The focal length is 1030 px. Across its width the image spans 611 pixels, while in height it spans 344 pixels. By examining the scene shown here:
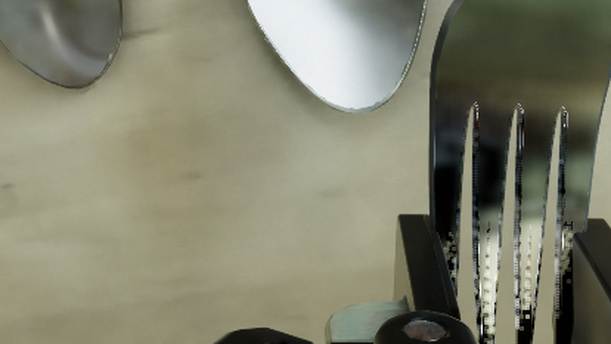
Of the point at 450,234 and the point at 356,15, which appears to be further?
the point at 356,15

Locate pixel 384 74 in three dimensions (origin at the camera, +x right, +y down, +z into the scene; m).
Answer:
(0.017, -0.021, 0.220)

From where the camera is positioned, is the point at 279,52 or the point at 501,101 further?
the point at 279,52

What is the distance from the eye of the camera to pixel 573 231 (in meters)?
0.159

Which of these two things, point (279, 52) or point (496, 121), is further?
point (279, 52)

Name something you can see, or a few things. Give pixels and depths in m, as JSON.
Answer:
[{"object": "silver fork", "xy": [495, 68], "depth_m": 0.154}]

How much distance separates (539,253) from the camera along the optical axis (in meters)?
0.159

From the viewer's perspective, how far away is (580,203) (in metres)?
0.159

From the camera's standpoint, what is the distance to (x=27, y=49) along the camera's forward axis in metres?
0.239

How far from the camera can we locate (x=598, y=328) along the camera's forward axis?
14.5 cm

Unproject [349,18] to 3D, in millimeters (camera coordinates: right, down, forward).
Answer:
(9, -33, 223)

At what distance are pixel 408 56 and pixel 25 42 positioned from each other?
8.9 centimetres

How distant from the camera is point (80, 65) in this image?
0.793 ft

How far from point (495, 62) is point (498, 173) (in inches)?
0.67

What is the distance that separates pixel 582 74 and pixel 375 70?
0.233 ft

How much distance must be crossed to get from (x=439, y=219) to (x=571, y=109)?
1.03 inches

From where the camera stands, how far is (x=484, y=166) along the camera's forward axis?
158 millimetres

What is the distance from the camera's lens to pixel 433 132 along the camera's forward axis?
15.7 centimetres
